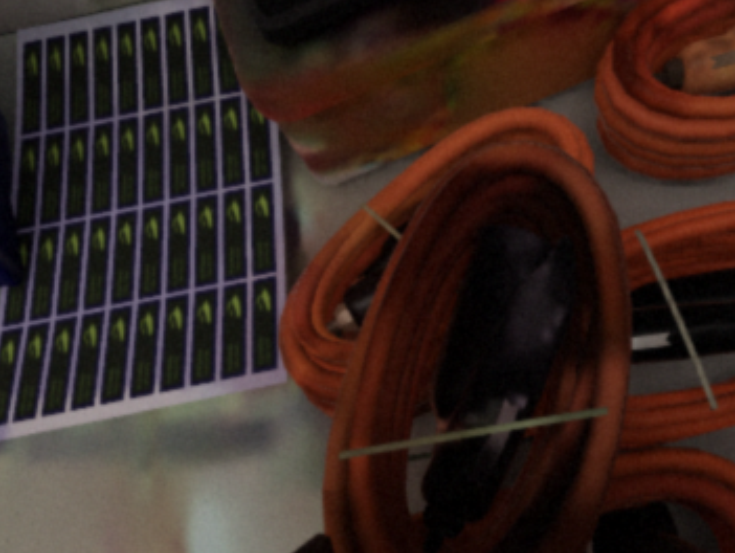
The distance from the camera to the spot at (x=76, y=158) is 12.3 inches.
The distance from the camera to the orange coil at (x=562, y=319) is 5.5 inches.
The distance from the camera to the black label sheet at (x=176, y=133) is 11.9 inches.
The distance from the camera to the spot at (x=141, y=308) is 10.8 inches.
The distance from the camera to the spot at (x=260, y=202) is 10.9 inches.
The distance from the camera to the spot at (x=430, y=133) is 10.3 inches.
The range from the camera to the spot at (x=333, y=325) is 8.2 inches.
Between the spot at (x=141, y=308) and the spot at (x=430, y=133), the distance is 6.4 inches.
